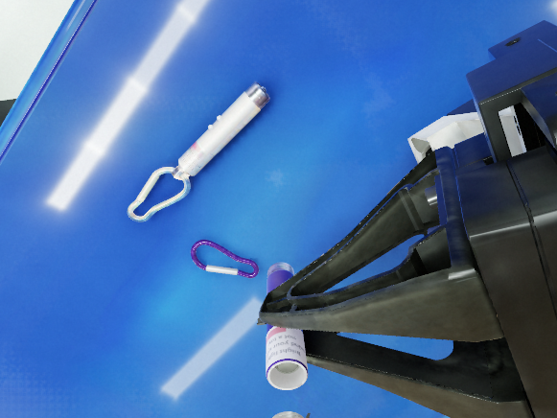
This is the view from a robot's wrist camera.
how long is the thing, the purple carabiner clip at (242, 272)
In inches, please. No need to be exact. Around 2 in
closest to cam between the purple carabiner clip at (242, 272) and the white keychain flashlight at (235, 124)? The white keychain flashlight
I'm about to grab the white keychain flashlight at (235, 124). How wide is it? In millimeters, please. Around 12 mm
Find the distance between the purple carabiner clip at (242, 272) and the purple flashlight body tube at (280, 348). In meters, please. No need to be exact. Around 0.14 m
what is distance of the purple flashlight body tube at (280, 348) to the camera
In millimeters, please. Around 117 mm
